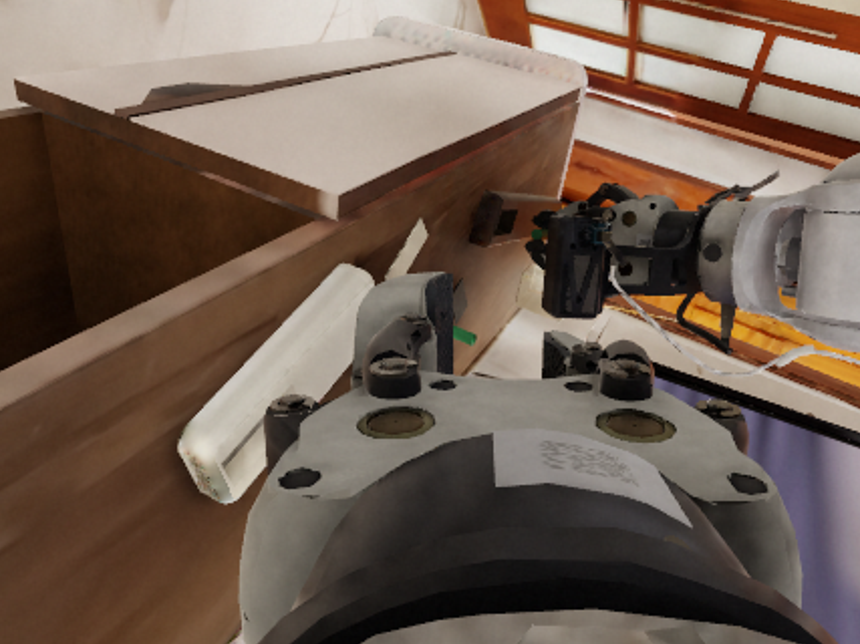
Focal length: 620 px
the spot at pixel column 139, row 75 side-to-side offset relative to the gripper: 27.0 cm left
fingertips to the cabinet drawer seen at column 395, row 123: 31.4 cm
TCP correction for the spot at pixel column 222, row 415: 12.4 cm left and 5.3 cm down
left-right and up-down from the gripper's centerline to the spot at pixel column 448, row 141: 2.9 cm left and 8.0 cm up
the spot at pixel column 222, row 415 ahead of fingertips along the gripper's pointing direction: 7.6 cm
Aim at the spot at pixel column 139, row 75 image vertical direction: up
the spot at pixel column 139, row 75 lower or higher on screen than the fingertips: higher
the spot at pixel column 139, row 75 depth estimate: 48.0 cm
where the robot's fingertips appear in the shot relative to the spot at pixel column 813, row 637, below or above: above
